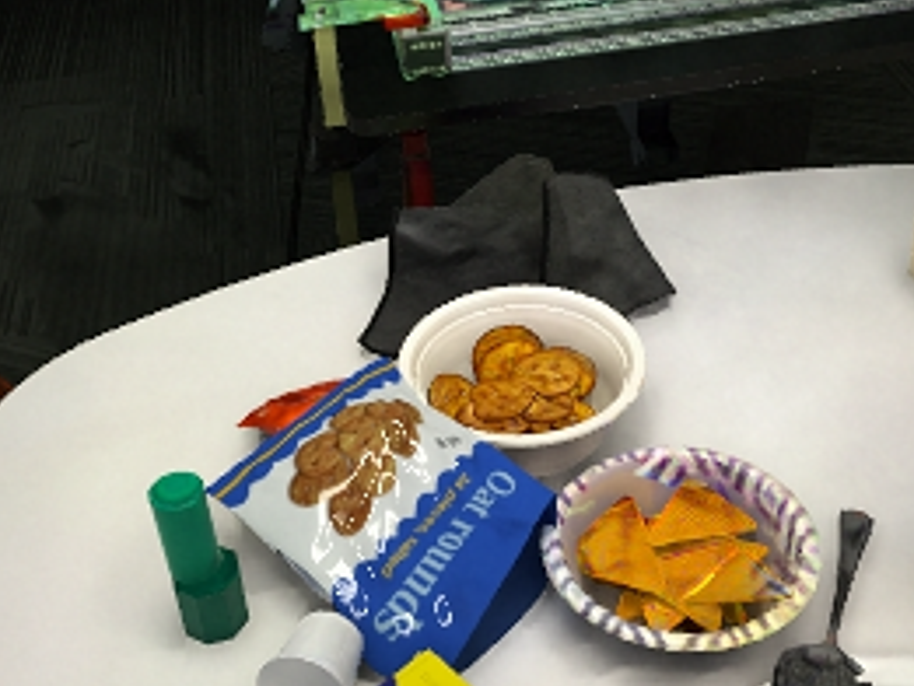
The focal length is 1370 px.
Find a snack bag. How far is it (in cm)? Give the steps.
Position in the image: (365, 498)
Edge pixels: (306, 413), (509, 629)
Size in pixels = √((509 − 306)² + (629 − 413)²) = 296 px
Real size ≈ 17.5 cm
Depth = focal length × real size / size in pixels = 1370 × 17.5 / 296 = 81.0 cm
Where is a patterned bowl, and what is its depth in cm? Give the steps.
Position in the image: (754, 484)
Edge pixels: (542, 549), (819, 549)
Size in pixels = 819 − 542 = 277 px
Real size ≈ 14.9 cm
Depth = focal length × real size / size in pixels = 1370 × 14.9 / 277 = 73.7 cm
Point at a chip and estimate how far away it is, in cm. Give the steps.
Position in the image: (618, 544)
Edge pixels: (578, 570), (647, 544)
Size in pixels = √((647 − 578)² + (570 − 544)²) = 74 px
Real size ≈ 4.2 cm
Depth = focal length × real size / size in pixels = 1370 × 4.2 / 74 = 77.8 cm
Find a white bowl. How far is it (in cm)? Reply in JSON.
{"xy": [565, 316], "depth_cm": 91.2}
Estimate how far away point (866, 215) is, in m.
1.067
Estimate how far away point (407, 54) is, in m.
1.094
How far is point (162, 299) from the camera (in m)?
2.307
